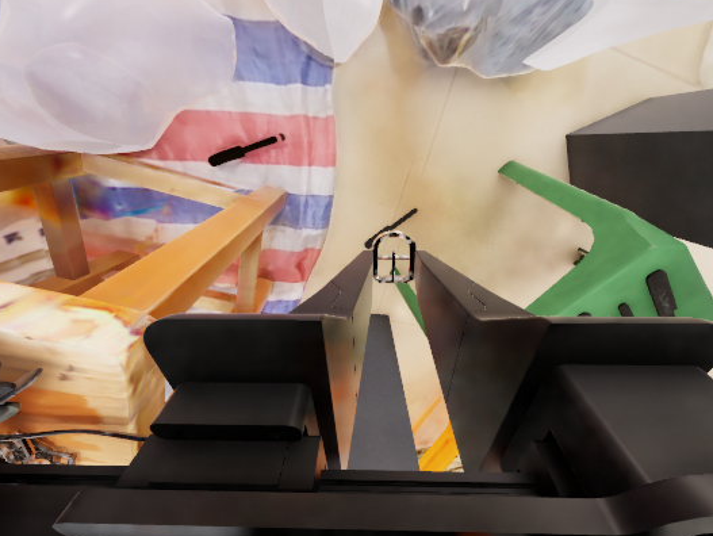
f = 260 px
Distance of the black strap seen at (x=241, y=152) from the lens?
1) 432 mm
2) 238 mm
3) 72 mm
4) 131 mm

1

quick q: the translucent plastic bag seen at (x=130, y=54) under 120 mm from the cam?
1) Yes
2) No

2

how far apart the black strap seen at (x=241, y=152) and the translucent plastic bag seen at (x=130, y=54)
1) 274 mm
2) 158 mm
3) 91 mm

2

